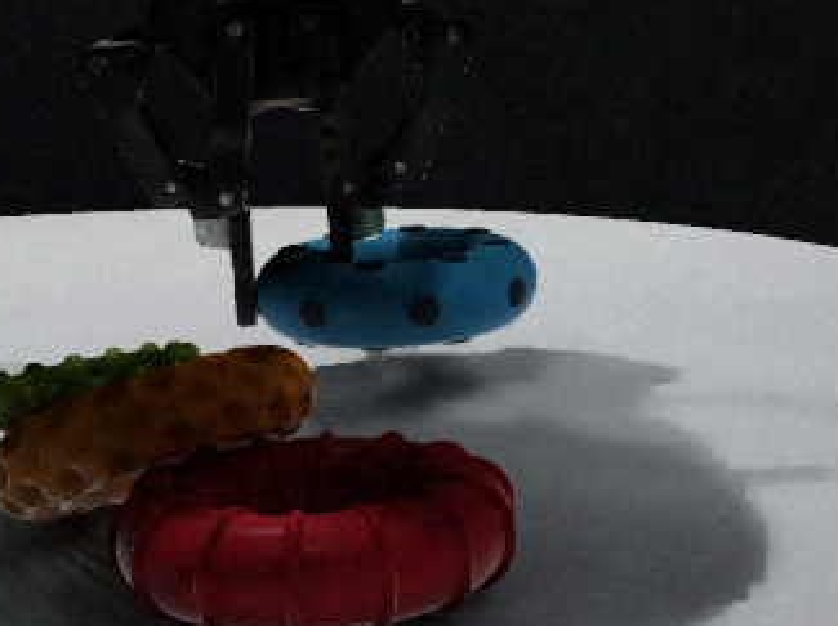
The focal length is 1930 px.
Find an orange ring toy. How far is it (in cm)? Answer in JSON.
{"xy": [223, 395], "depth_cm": 47.1}
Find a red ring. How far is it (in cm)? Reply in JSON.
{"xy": [246, 557], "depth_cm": 41.5}
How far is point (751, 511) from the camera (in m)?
0.49
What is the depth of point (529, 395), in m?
0.63
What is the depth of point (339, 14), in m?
0.65
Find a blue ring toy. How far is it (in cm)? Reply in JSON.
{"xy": [344, 300], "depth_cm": 62.0}
